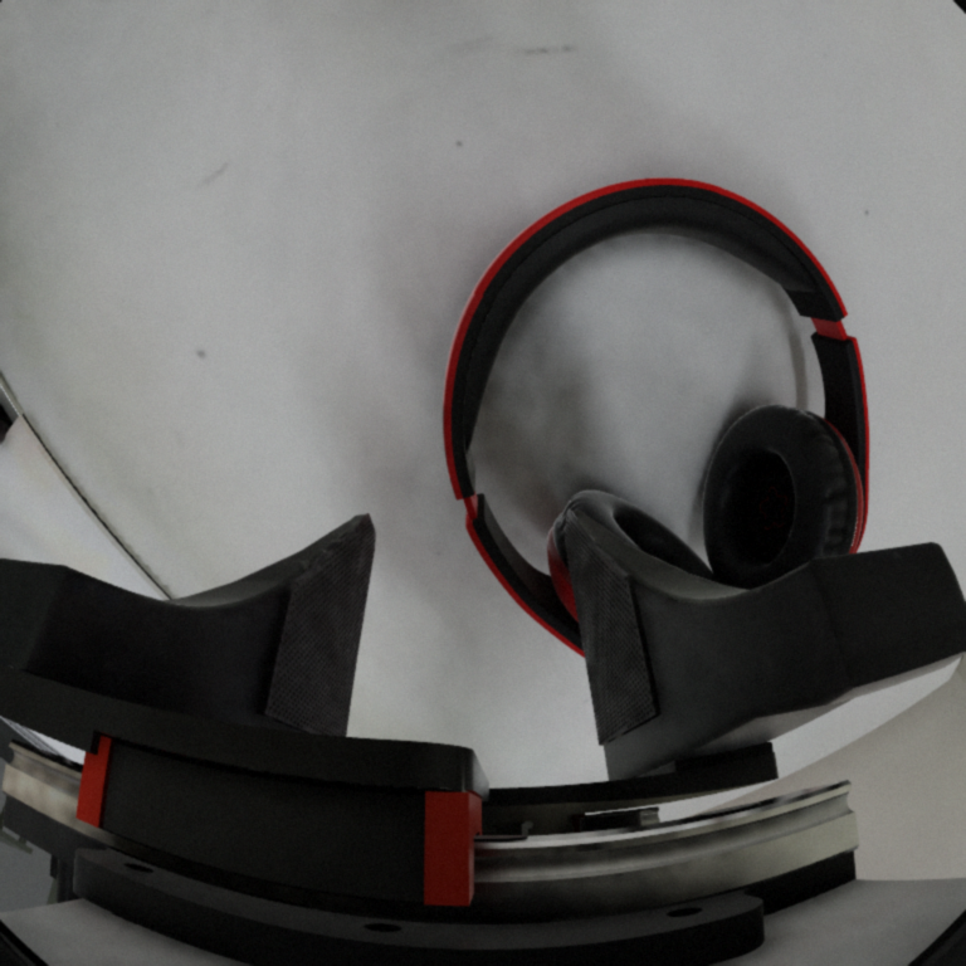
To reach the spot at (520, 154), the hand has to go right.
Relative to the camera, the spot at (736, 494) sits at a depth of 0.21 m.
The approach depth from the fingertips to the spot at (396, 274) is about 0.09 m.
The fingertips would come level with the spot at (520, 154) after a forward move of 0.10 m.
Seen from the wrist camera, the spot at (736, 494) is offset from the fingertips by 0.12 m right.
